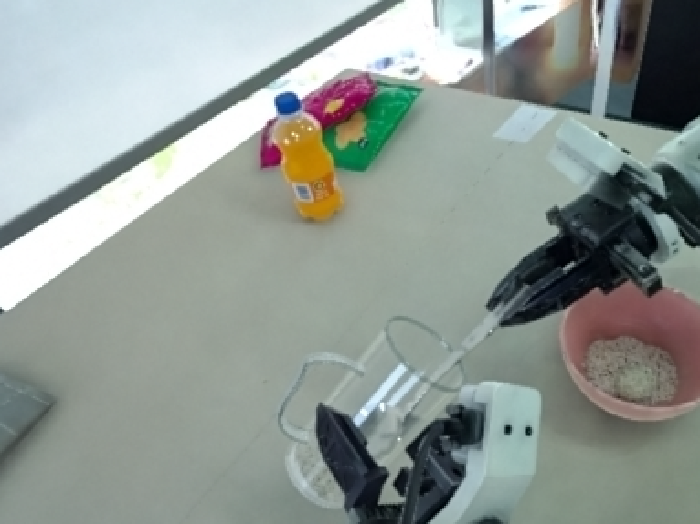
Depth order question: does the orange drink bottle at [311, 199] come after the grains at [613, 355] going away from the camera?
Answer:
yes
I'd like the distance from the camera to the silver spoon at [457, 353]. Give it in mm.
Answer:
345 mm
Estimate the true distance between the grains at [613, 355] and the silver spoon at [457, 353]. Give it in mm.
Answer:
197 mm
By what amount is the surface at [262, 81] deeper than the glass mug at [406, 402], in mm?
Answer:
773 mm
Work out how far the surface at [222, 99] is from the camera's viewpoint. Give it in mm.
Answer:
1036 mm
